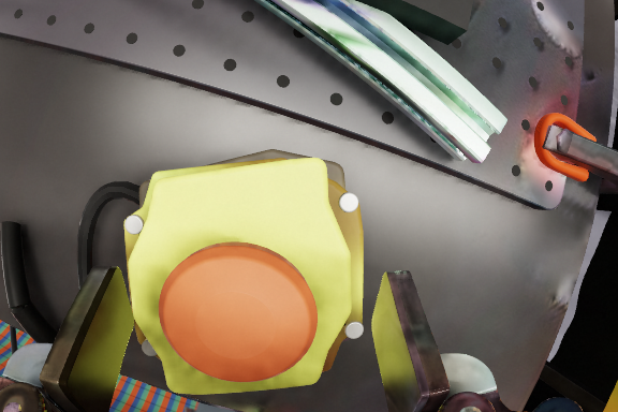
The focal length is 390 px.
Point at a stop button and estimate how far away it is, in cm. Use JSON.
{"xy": [245, 315], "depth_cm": 9.2}
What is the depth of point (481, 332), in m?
0.186
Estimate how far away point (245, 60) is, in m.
0.172
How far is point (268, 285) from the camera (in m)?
0.093
